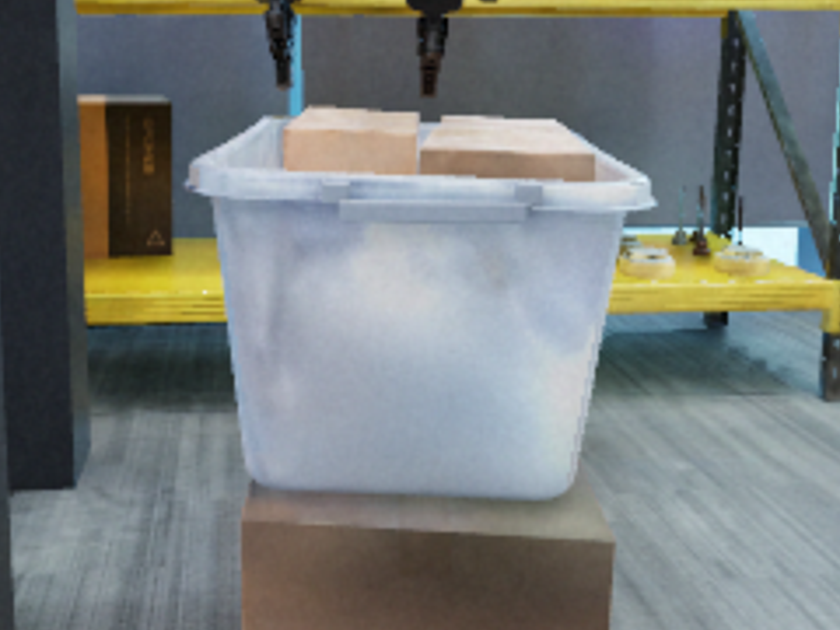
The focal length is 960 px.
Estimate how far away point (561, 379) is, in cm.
94.3
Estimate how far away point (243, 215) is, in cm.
92.4
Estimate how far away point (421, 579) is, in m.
0.940
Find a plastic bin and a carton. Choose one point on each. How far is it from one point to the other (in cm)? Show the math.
Plastic bin: at (372, 390), depth ≈ 96.2 cm
Carton: at (456, 579), depth ≈ 93.6 cm
Difference in the image plane ≈ 19.6 cm
Depth difference = 96.2 - 93.6 = 2.6 cm
Total distance = √(difference in the image plane² + depth difference²) = √(19.6² + 2.6²) = 19.8 cm
